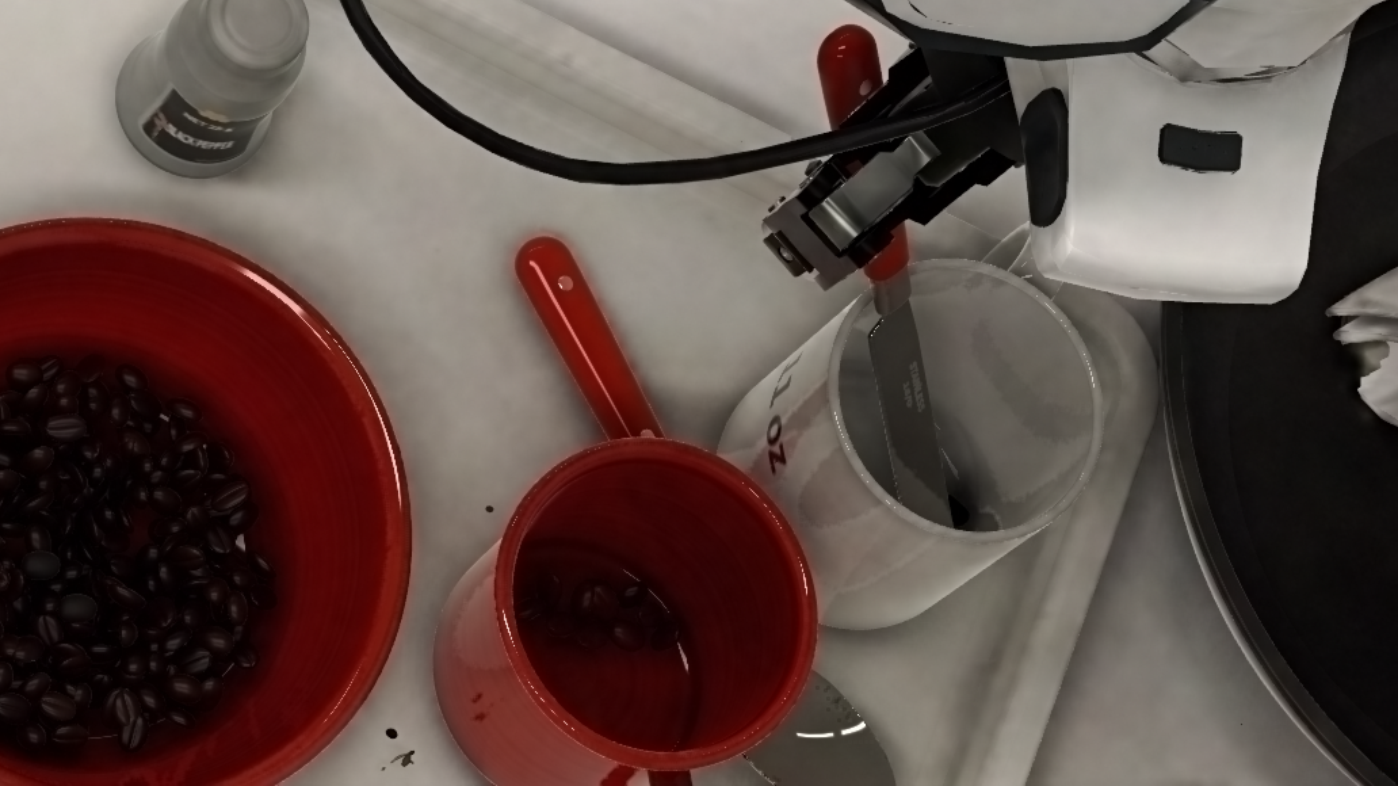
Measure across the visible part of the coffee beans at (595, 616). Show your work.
Real span ≈ 2.1 cm
Opposite edges: (594, 650), (598, 578)
Span in pixels = √((598 - 594)² + (650 - 578)²) = 72 px
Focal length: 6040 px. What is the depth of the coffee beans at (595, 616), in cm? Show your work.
Distance from the camera = focal length × real span / span in pixels = 6040 × 2.1 / 72 = 176.2 cm
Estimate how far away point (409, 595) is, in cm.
166.7
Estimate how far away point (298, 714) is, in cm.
159.8
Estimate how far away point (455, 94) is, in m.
1.723
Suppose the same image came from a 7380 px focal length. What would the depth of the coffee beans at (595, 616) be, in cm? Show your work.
Distance from the camera = focal length × real span / span in pixels = 7380 × 2.1 / 72 = 215.2 cm
